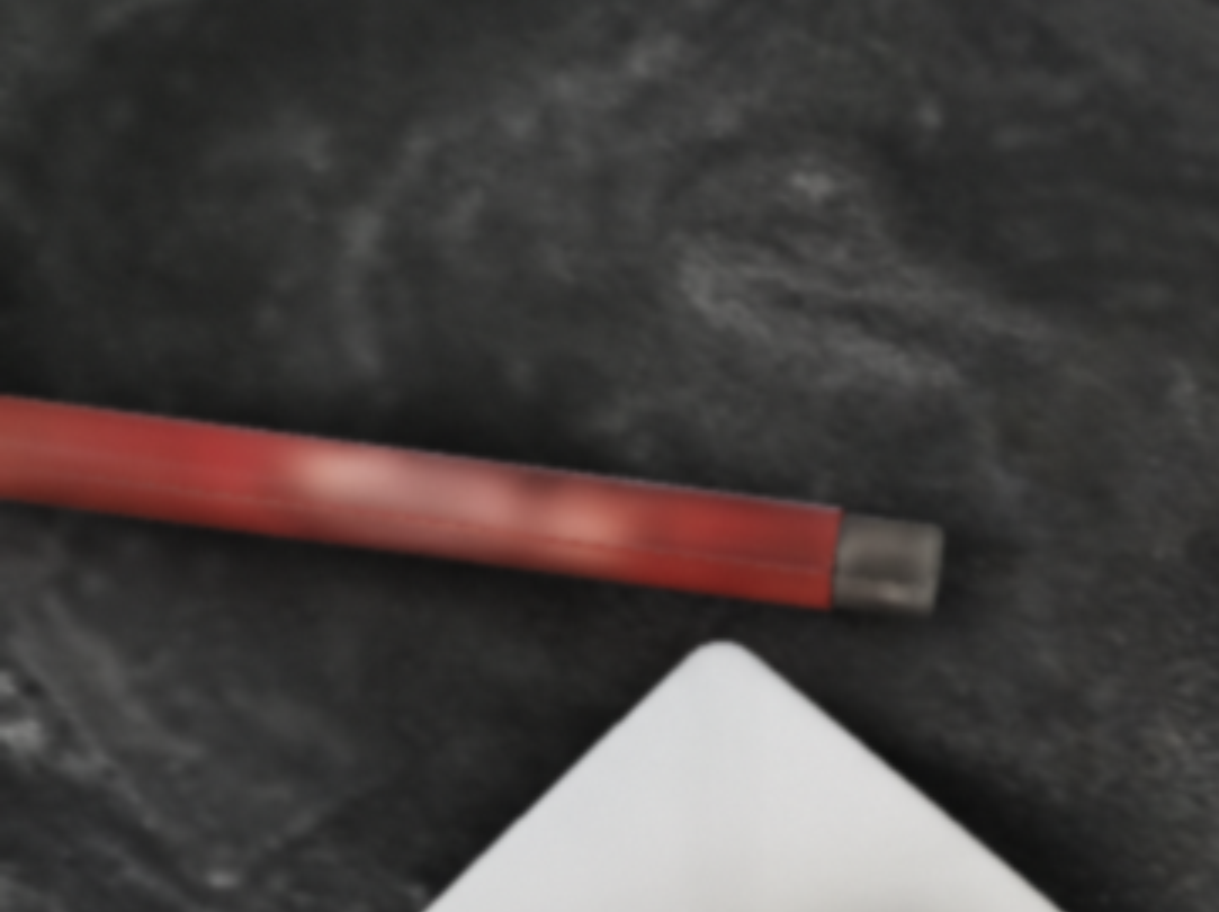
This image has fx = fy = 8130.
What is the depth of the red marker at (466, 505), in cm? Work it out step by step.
Physical size ≈ 1.2 cm
Opposite edges: (460, 559), (473, 459)
Apparent size = √((473 − 460)² + (559 − 459)²) = 101 px
Depth = focal length × physical size / apparent size = 8130 × 1.2 / 101 = 96.6 cm
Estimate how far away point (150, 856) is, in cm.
99.2
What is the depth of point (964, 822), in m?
0.995
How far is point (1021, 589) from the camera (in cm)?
100.8
